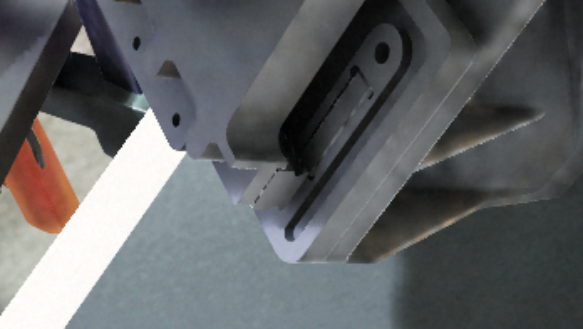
### Work out how far the surface at (567, 99) is from the camera's viewpoint. (in centimeters) Reply in plain English.
The surface at (567, 99) sits about 25.5 centimetres away.

### Work out how far the surface at (453, 219) is from the camera's viewpoint. (in centimeters) Reply in plain English.
The surface at (453, 219) sits about 25.4 centimetres away.

### Work out how far the surface at (317, 167) is from the camera's viewpoint. (in centimeters) Reply in plain English.
The surface at (317, 167) sits about 21.7 centimetres away.

### Work out how far the surface at (114, 289) is from the camera's viewpoint. (in centimeters) Reply in plain English.
The surface at (114, 289) sits about 35.4 centimetres away.

### Work out how far the surface at (81, 266) is from the camera's viewpoint. (in centimeters) Reply in plain English.
The surface at (81, 266) sits about 36.5 centimetres away.

### Work out how far the surface at (201, 108) is from the camera's viewpoint. (in centimeters) Reply in plain English.
The surface at (201, 108) sits about 21.4 centimetres away.

### Estimate, in the real 3D scene, the distance from the surface at (317, 167) to the surface at (81, 266). (in centimeters) Reply in plain English.
Estimated: 16.2 centimetres.

### please estimate depth for the surface at (29, 266)
(in centimeters) Reply in plain English.
It's about 130.0 centimetres away.

